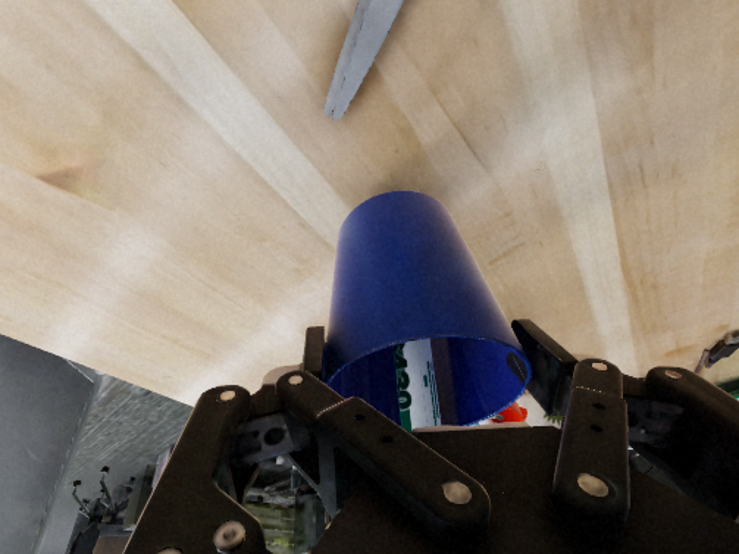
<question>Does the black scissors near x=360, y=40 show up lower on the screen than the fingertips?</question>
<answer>no</answer>
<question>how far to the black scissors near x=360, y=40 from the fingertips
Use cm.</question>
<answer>12.0</answer>
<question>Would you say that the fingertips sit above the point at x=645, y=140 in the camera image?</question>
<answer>no</answer>
